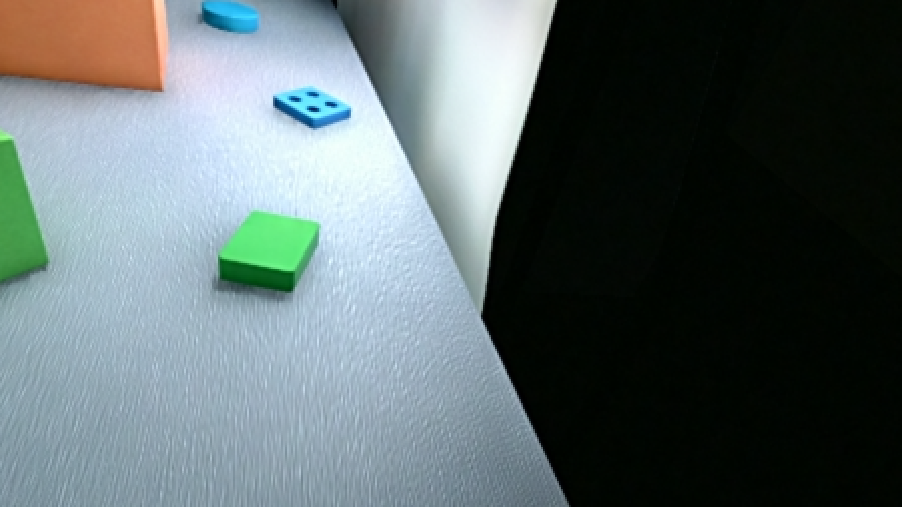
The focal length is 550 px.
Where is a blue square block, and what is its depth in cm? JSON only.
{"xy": [309, 109], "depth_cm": 42.7}
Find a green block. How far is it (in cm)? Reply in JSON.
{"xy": [273, 245], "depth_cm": 28.1}
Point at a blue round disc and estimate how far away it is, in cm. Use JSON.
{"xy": [237, 21], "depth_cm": 52.2}
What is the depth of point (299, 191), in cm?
35.2
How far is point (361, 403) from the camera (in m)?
0.239
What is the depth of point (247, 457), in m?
0.207
